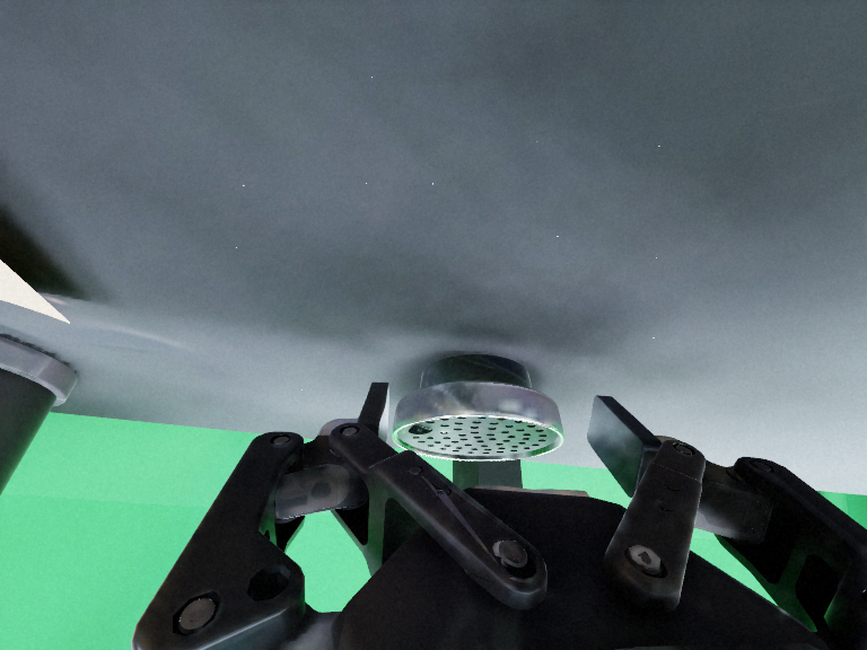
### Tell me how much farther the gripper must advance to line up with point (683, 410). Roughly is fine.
approx. 7 centimeters

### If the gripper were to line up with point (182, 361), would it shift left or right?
left

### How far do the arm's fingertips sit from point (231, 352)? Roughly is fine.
approx. 14 centimeters

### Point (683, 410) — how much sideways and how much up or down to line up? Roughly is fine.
right: 14 centimeters, down: 4 centimeters

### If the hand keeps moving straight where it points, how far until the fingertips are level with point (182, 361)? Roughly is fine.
approx. 5 centimeters

